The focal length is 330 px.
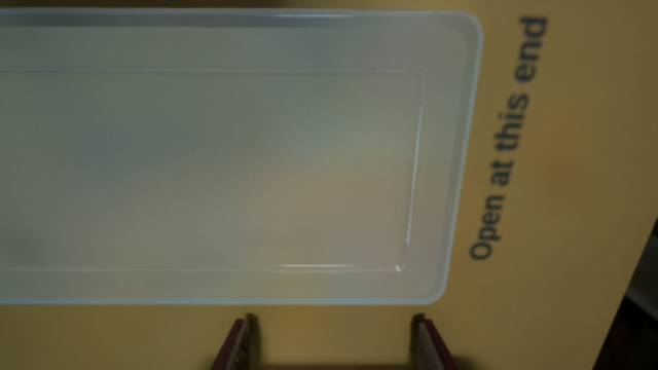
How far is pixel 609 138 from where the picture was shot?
0.131 m

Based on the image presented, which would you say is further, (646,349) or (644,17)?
(646,349)

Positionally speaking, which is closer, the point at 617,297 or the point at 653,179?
the point at 653,179

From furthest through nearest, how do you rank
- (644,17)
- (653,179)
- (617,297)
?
(617,297) > (653,179) > (644,17)

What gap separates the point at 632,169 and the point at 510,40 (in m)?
0.077

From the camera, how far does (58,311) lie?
0.525ft

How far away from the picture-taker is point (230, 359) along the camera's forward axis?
12.4cm

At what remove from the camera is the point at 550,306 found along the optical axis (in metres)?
0.160

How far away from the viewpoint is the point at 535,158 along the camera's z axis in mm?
134

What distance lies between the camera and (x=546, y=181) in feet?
0.450

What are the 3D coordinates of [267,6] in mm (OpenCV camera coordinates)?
(-21, -62, 114)

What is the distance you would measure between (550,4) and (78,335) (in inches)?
9.90

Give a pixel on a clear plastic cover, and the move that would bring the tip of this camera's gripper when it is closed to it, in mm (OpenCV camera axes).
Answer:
(294, 150), offset (-16, -85, -20)

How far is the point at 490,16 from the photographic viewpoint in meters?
0.116

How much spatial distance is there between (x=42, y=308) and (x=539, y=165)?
23.7 centimetres

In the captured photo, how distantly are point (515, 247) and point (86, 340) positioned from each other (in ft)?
0.702

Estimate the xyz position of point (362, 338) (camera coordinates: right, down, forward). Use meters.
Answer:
(0.017, 0.078, 0.166)

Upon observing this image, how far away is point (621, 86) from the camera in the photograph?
0.407 ft
